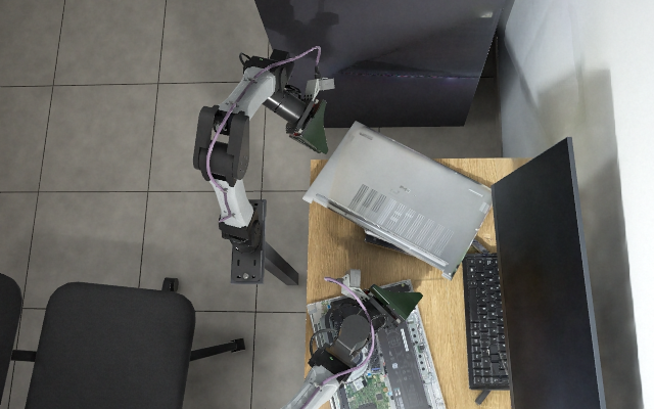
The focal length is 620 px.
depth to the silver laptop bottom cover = 1.46m
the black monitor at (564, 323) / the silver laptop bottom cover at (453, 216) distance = 0.43m
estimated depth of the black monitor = 1.09m
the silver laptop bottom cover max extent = 0.39m
